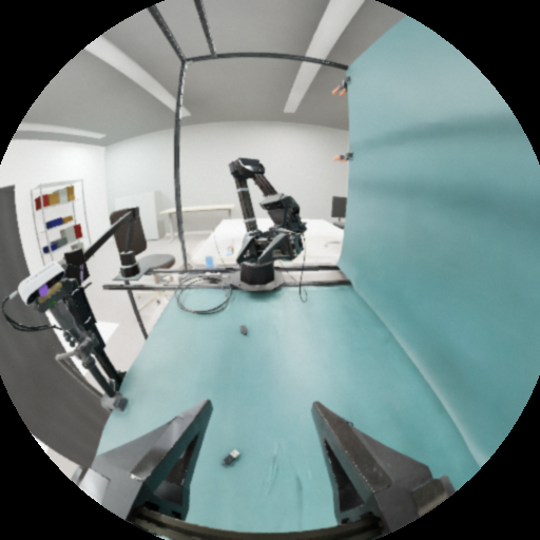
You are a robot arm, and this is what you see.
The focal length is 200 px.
Prompt: Point column 291, row 329: nearer than 90 cm to the end effector's fingertips?
(1) No
(2) Yes
Response: 2

Prompt: Point column 285, row 244: nearer than 86 cm to the end effector's fingertips?
(1) Yes
(2) No
Response: 1

Prompt: Point column 239, row 467: nearer than 60 cm to the end effector's fingertips?
(1) No
(2) Yes
Response: 2

